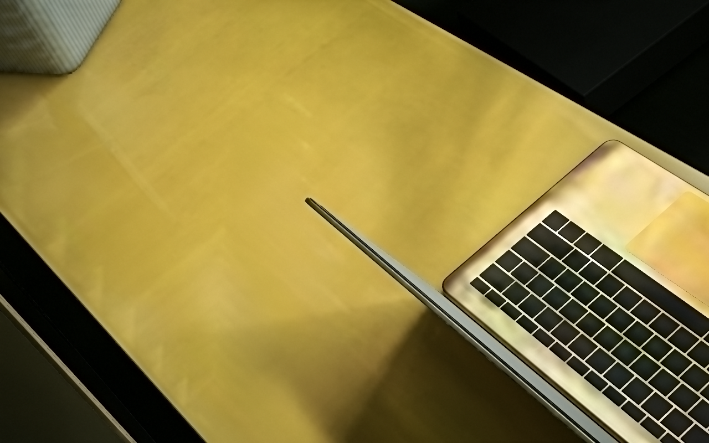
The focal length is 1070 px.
depth of the surface at (609, 47): 190.0 cm
the surface at (174, 367) distance from the surface at (428, 2): 152.5 cm
farther one between the surface at (428, 2) and the surface at (530, 422): the surface at (428, 2)
which farther the surface at (544, 9) or the surface at (647, 283): the surface at (544, 9)
d(the surface at (583, 336), the surface at (647, 283)): 6.9 cm
